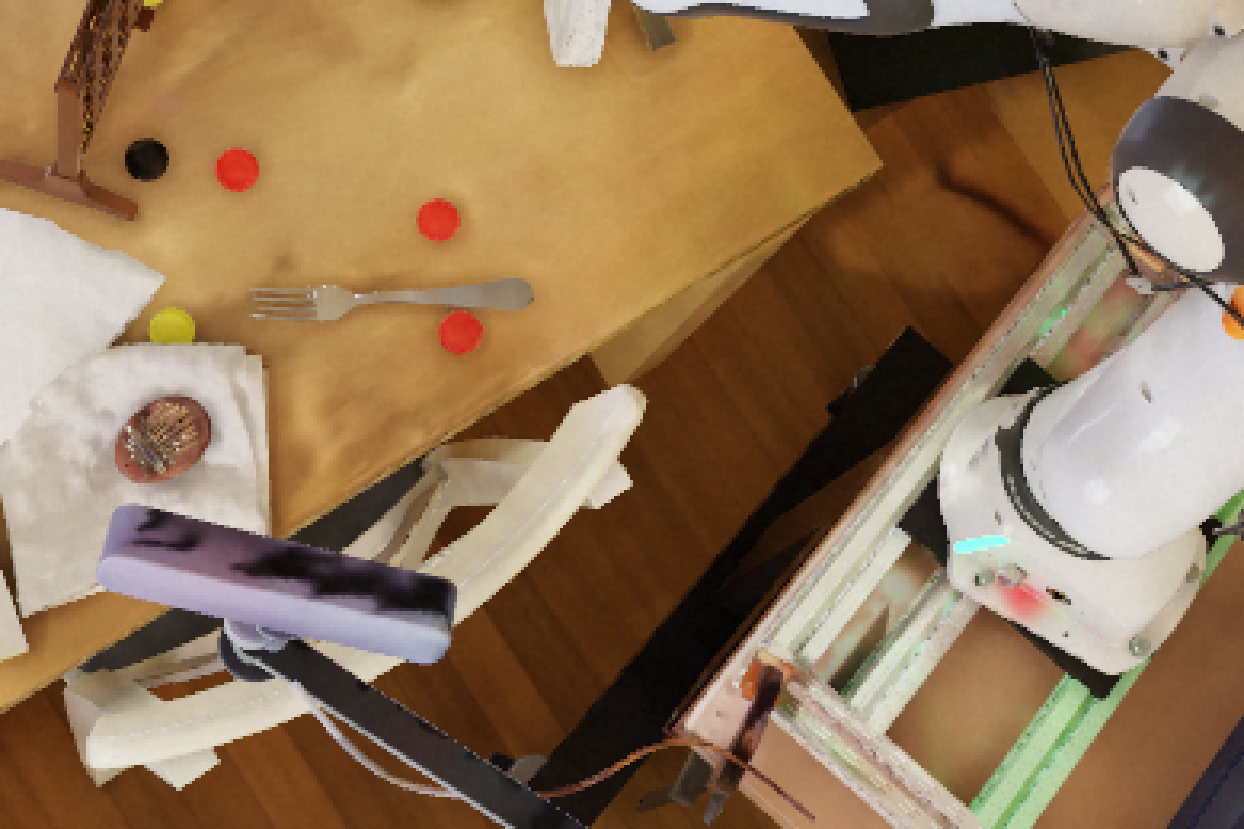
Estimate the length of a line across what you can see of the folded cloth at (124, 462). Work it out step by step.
True span ≈ 18.9 cm
Opposite edges: (3, 502), (267, 416)
Apparent span = √((267 - 3)² + (502 - 416)²) = 278 px
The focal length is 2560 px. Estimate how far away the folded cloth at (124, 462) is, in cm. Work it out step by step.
Distance = focal length · true span / apparent span = 2560 · 18.9 / 278 = 174.0 cm
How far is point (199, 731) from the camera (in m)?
1.606
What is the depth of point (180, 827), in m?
2.455
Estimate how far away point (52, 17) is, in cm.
188.1
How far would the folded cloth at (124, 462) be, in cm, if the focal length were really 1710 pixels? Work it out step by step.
Distance = focal length · true span / apparent span = 1710 · 18.9 / 278 = 116.3 cm
